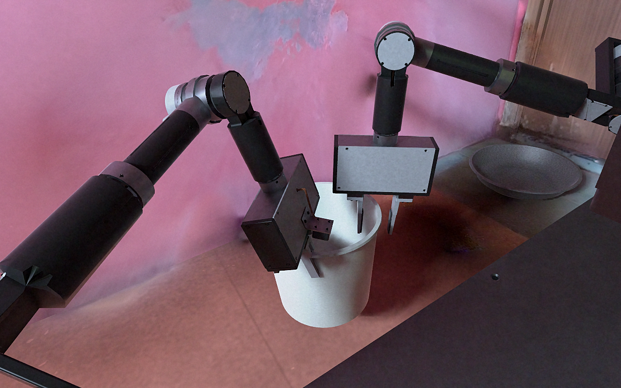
Query: How far into the scene is the spot at (251, 336), counting from the camera?
[a] 78.7 centimetres
[b] 53.1 centimetres
Result: a
Query: Say the depth of the spot at (262, 151).
[a] 23.1 centimetres
[b] 44.5 centimetres
[c] 85.6 centimetres
Result: b
Query: I'd like to know which is nearer the camera: the grey pan at (559, 175) or the spot at (263, 331).
[a] the spot at (263, 331)
[b] the grey pan at (559, 175)
Result: a
